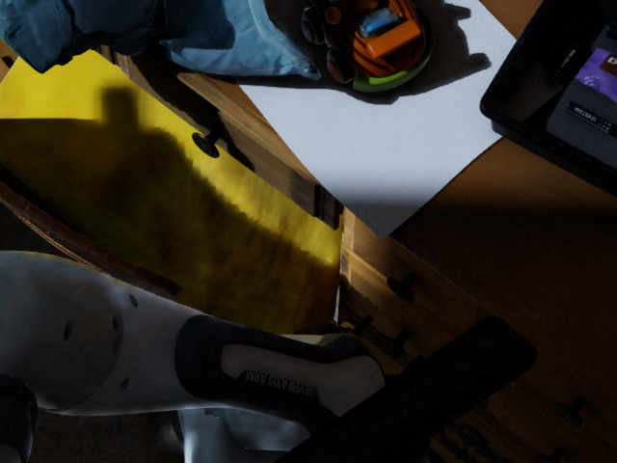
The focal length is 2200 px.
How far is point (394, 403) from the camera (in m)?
1.267
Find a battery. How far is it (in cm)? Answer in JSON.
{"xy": [587, 119], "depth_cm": 188.5}
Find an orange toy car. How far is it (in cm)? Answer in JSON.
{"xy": [368, 42], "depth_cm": 186.5}
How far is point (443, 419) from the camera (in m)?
1.269
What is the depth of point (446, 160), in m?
1.882
